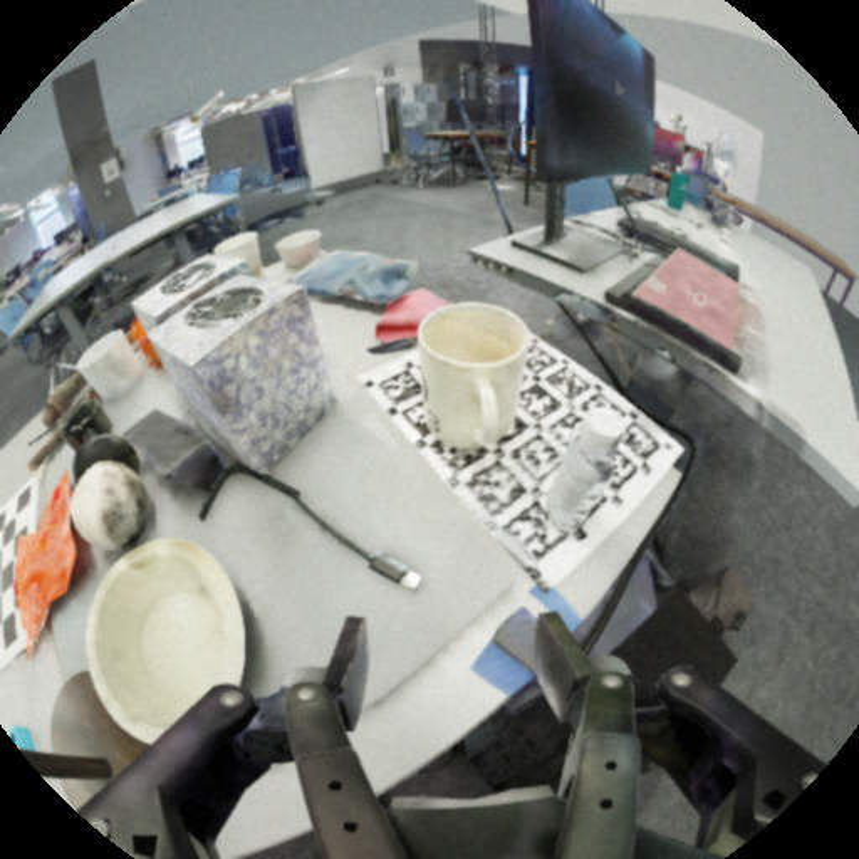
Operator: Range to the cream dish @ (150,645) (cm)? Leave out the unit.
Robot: 18.6
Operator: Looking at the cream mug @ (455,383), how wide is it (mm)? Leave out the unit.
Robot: 77
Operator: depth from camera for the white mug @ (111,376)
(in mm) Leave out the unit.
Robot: 356
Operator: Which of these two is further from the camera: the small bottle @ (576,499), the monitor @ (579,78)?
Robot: monitor
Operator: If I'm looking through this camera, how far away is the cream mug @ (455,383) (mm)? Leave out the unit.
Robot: 252
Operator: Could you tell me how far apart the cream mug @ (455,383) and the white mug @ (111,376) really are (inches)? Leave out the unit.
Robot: 18.6
